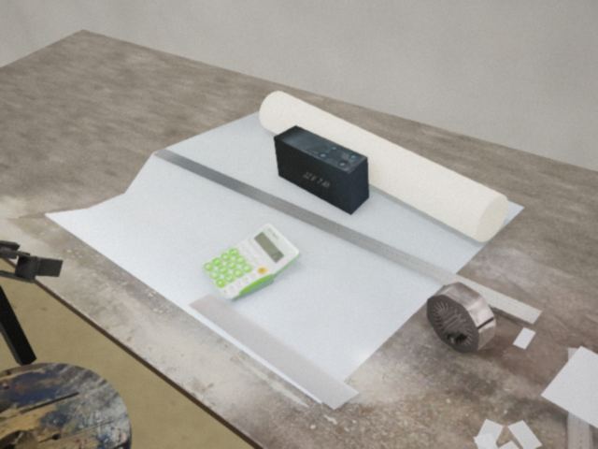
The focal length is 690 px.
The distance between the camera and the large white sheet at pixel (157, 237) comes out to 4 feet.
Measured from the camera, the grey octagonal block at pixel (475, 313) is 3 feet away.
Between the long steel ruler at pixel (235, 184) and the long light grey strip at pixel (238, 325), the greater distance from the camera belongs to the long steel ruler.
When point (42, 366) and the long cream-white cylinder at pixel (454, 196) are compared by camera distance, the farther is point (42, 366).
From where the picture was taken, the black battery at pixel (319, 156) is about 4 feet away.
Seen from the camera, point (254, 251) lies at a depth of 4 feet.
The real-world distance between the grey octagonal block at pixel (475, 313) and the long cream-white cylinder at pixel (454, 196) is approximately 1 foot.
